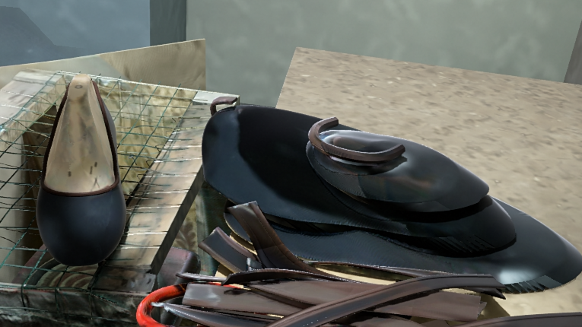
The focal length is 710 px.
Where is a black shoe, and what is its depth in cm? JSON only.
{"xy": [89, 180], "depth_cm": 63.7}
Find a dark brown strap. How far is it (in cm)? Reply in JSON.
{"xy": [312, 296], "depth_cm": 45.3}
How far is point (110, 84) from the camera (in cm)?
93.5
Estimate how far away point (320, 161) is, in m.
0.548
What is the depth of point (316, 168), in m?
0.550
